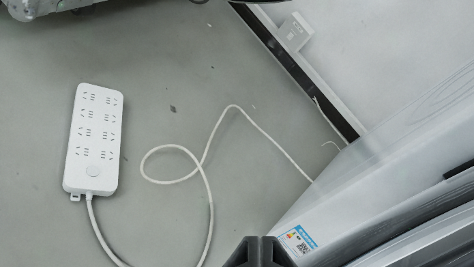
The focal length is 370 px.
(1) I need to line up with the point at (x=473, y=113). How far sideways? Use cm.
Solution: 26.5 cm to the right.
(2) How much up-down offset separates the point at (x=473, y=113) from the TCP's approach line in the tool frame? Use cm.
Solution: 0.7 cm up.
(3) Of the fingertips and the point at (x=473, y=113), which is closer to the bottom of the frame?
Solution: The fingertips.
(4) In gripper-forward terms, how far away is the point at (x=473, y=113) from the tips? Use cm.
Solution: Approximately 36.3 cm.
